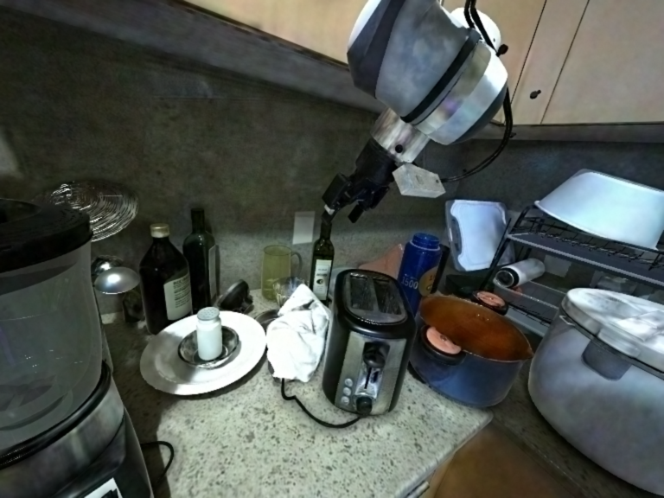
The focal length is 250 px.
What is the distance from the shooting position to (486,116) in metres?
0.26

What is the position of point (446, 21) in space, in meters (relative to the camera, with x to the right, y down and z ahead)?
(0.108, -0.214, 0.231)

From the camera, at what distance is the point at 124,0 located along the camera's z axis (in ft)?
1.04

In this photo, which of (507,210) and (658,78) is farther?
(507,210)

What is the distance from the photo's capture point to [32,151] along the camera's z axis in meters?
0.45

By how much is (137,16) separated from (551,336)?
2.956 ft

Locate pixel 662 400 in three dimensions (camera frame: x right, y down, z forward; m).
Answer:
(0.468, 0.215, 0.349)

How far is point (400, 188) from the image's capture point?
350 mm

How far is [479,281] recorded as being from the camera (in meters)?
0.98

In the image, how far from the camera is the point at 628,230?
609 mm

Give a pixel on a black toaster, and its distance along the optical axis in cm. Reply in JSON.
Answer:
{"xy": [370, 373], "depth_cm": 41.0}

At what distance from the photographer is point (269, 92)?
617 millimetres

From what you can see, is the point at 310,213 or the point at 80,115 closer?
the point at 80,115

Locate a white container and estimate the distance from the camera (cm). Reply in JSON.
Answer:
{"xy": [635, 216], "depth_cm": 60.0}

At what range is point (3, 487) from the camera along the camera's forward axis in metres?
0.21

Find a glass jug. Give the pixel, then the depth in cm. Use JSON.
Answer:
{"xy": [274, 261], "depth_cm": 70.6}

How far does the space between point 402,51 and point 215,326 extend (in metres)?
0.52

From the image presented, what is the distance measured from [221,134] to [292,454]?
2.189ft

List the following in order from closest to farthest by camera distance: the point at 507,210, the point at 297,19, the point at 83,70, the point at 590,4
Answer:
1. the point at 297,19
2. the point at 83,70
3. the point at 590,4
4. the point at 507,210

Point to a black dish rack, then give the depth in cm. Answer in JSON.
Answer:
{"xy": [610, 263], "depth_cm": 68.1}

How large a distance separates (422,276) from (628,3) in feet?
2.36

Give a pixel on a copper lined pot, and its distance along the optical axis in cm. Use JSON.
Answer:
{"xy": [473, 357], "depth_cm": 45.7}
